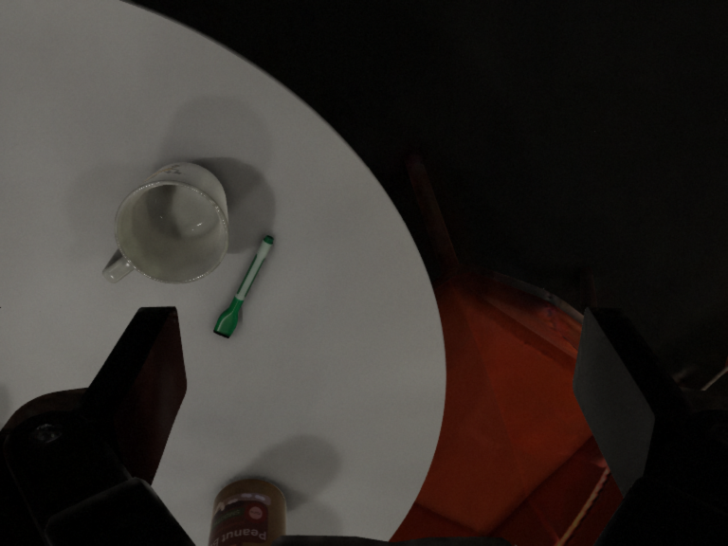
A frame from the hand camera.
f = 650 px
Prompt: What's farther from the viewpoint: point [27, 410] or the white cup located at [172, 212]?
Response: the white cup located at [172, 212]

Prompt: What's the spatial distance between point [384, 305] and the white cup located at [172, 212], in centimeters?
Response: approx. 23.8 centimetres

Prompt: 150 centimetres — is point [245, 426] closer than that to the camera? (yes/no)
Response: yes

Prompt: Please compute the straight-line distance between point [584, 445] and point [427, 502]. Give it in centimeters.
Response: approx. 31.4 centimetres

